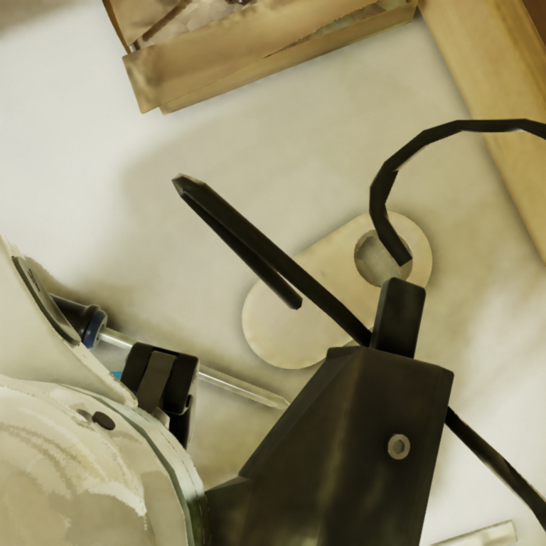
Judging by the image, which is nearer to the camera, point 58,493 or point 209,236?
point 58,493

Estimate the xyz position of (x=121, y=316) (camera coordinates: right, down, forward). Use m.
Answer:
(-0.077, 0.022, 0.473)

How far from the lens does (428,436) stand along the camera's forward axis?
0.269m

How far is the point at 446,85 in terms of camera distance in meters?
0.486

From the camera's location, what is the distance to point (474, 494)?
45.3cm

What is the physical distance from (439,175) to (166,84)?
14.6cm

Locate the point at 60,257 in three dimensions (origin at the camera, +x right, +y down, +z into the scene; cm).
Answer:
(-11.0, -0.8, 47.8)

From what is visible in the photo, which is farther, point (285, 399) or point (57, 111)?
point (57, 111)

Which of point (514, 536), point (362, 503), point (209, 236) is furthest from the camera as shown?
point (209, 236)

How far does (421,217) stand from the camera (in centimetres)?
47.6

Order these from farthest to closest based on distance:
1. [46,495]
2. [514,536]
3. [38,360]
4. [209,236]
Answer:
[209,236], [514,536], [38,360], [46,495]

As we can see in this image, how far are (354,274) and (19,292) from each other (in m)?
0.241

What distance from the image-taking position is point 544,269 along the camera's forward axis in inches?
18.48

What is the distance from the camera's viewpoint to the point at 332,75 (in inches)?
19.25

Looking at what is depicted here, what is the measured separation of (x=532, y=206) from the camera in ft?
1.481

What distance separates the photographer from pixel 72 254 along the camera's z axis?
1.570 feet

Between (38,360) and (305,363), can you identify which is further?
(305,363)

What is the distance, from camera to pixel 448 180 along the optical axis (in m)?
0.478

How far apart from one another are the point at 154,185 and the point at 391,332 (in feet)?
0.771

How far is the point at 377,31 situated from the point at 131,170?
0.484ft

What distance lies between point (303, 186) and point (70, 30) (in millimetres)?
152

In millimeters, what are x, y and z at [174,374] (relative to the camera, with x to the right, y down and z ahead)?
(-38, 39, 357)

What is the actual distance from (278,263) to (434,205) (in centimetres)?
22.1
